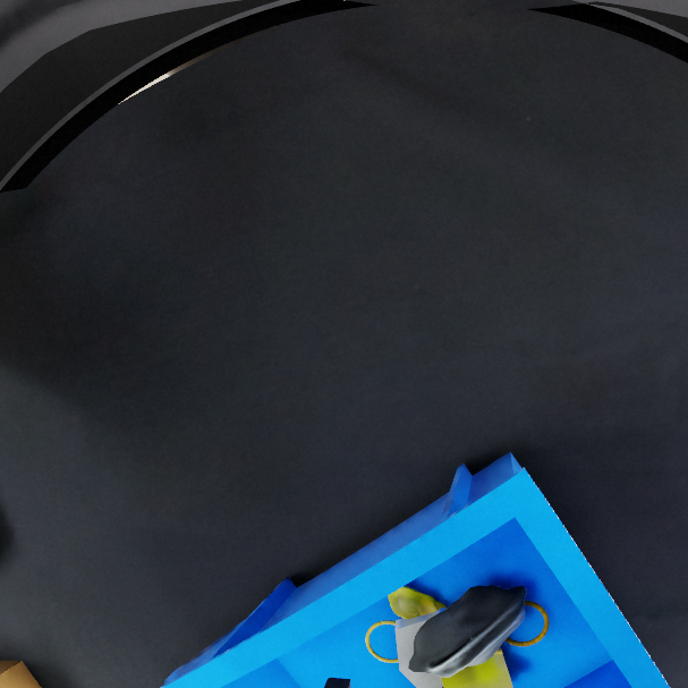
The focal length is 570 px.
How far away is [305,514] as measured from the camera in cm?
22.3

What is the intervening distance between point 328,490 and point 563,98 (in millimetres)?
181

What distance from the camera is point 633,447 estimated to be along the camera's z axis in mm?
191

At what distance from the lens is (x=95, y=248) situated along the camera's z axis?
0.829 ft

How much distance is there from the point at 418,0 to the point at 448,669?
0.272 m

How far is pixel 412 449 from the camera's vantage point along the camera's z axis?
21.3cm

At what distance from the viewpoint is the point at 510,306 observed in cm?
20.4

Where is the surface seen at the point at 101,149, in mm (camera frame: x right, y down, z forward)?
(-120, -96, 254)

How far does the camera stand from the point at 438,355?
0.211 m

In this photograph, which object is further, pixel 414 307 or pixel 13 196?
pixel 13 196

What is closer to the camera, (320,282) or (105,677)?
(320,282)

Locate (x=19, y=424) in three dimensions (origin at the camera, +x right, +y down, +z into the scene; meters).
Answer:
(-0.170, 0.037, 0.265)

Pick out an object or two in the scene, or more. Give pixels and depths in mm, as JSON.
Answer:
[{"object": "dark crumpled wrapper", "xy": [495, 616], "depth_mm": 187}, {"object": "yellow binder clip", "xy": [473, 681], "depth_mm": 189}]

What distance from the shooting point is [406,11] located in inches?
8.55

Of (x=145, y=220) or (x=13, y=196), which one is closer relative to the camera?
(x=145, y=220)

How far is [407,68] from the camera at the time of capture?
0.216 m

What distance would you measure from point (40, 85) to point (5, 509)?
0.324 m

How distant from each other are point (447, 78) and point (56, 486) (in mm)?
258
